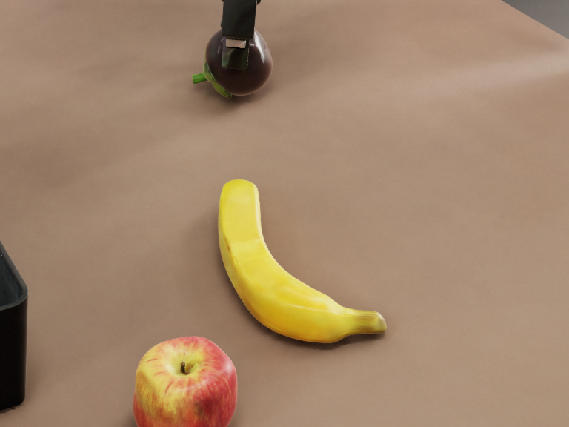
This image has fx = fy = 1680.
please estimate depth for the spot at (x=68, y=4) Looks like 162 cm.
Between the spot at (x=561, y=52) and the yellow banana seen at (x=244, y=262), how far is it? My estimate is 47 cm.
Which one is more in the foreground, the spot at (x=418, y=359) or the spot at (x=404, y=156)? Should be the spot at (x=418, y=359).
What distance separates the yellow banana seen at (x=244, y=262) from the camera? Maybe 127 cm.
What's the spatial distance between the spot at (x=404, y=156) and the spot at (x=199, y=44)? 24 cm
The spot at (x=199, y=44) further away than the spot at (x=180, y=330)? Yes
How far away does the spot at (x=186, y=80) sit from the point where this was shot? About 152 cm from the camera.
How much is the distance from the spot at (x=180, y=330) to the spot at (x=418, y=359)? 18 cm or so.
